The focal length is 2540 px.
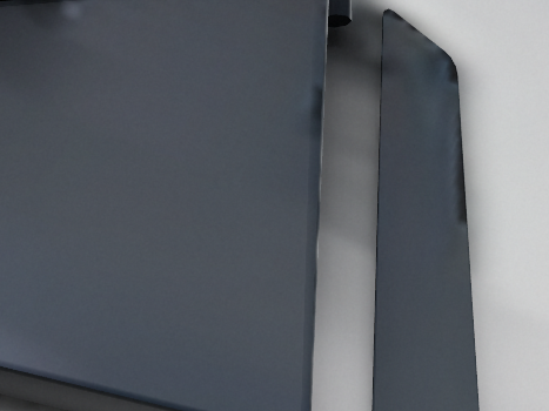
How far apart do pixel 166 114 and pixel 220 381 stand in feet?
0.23

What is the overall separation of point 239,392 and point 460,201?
3.42 inches

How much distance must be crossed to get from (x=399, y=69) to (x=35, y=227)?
111 millimetres

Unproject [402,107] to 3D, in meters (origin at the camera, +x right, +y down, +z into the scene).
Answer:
(0.034, -0.026, 0.673)

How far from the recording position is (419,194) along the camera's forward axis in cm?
66.6

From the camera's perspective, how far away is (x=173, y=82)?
25.38 inches

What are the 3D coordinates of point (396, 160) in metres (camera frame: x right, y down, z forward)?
(0.032, -0.012, 0.669)

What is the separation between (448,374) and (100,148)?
0.347 ft

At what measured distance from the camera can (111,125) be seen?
2.102 ft

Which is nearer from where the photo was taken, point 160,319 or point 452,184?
point 160,319

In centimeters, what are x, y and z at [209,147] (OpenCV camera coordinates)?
(-1.6, -1.5, 63.9)

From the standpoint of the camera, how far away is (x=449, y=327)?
65.4 cm

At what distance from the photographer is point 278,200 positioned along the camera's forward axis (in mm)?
635

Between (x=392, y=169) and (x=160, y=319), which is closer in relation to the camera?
(x=160, y=319)

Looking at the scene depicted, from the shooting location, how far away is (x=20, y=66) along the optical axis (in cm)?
64.6

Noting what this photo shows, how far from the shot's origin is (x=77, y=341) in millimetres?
623

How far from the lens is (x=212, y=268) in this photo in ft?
2.06

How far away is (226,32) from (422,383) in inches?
4.05

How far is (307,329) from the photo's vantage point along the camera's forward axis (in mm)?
625

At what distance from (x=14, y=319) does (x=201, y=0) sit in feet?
0.32
